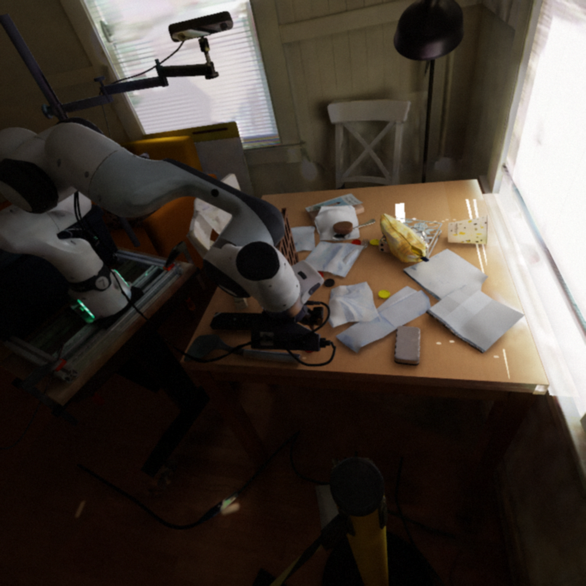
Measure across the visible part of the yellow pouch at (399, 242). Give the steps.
Actual span ≈ 9.3 cm
Edge pixels: (389, 252), (412, 230)
Apparent span = √((412 - 389)² + (252 - 230)²) = 32 px
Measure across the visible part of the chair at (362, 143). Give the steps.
Actual span ≈ 36.6 cm
Edge pixels: (335, 146), (402, 140)
Apparent span = √((402 - 335)² + (146 - 140)²) = 67 px
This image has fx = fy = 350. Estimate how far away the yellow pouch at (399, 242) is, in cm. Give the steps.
Distance from the camera = focal length · actual span / apparent span = 350 · 9.3 / 32 = 101.7 cm
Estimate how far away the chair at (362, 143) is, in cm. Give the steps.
Distance from the camera = focal length · actual span / apparent span = 350 · 36.6 / 67 = 191.2 cm
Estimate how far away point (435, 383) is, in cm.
81.4
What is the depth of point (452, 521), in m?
1.21
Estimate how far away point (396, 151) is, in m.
1.80
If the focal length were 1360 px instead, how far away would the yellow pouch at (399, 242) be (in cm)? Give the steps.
Distance from the camera = focal length · actual span / apparent span = 1360 · 9.3 / 32 = 395.3 cm
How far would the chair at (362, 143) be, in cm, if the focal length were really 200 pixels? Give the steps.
Distance from the camera = focal length · actual span / apparent span = 200 · 36.6 / 67 = 109.3 cm
